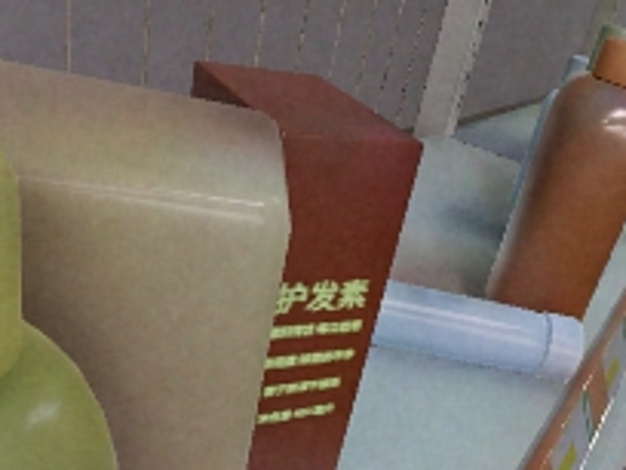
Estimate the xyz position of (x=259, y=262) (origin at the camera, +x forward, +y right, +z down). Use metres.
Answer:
(0.138, -0.010, 0.006)

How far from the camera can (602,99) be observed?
450mm

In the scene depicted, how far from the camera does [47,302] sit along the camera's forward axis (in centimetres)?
13.8

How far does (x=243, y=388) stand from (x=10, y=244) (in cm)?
6.8

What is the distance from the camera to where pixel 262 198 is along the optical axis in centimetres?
13.7

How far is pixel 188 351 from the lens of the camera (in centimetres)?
14.5

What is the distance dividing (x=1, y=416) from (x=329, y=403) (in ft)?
0.624

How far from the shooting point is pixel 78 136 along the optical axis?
0.144 meters

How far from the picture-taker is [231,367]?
0.147 metres

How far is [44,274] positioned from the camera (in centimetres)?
13.6

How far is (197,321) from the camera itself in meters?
0.142

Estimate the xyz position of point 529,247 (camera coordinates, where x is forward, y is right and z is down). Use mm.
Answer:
(488, 155, 11)

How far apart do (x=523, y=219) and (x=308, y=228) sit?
1.001 ft
